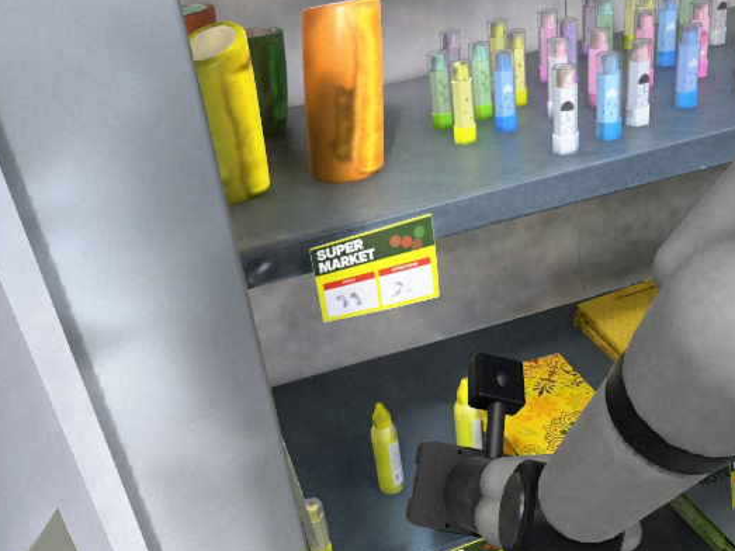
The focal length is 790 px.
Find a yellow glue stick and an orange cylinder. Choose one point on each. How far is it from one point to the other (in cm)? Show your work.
Yellow glue stick: at (464, 76), depth ≈ 72.8 cm
Orange cylinder: at (350, 156), depth ≈ 70.3 cm
Gap in the image plane ≈ 13.0 cm
Depth gap = 72.8 − 70.3 = 2.5 cm
Distance = √(gap in the image plane² + depth gap²) = √(13.0² + 2.5²) = 13.2 cm
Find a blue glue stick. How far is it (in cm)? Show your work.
Pixel: (502, 100)
Edge pixels: (502, 49), (507, 131)
Apparent size = √((507 − 502)² + (131 − 49)²) = 82 px
Actual size ≈ 7.7 cm
Depth = focal length × actual size / apparent size = 790 × 7.7 / 82 = 74.2 cm
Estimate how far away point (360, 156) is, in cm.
70.6
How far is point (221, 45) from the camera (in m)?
0.686
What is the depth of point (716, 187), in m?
0.299
